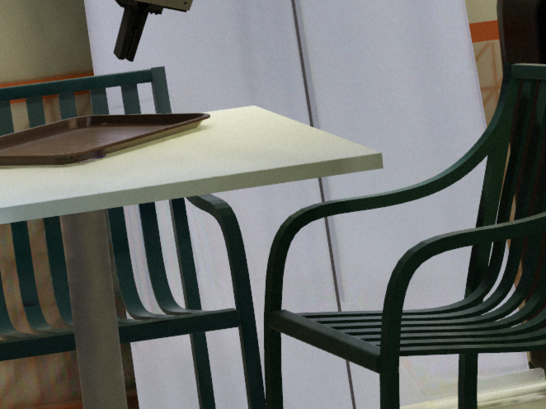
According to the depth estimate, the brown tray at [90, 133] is 4.08 meters from the camera.
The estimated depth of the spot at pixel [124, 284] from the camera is 4.45 meters.
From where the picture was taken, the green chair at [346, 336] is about 3.78 meters away.
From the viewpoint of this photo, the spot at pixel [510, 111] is 4.19 meters away.
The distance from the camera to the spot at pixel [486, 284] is 4.15 meters.
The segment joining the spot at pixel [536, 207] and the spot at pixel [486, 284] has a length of 0.19 meters.
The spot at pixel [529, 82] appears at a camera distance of 4.14 meters.
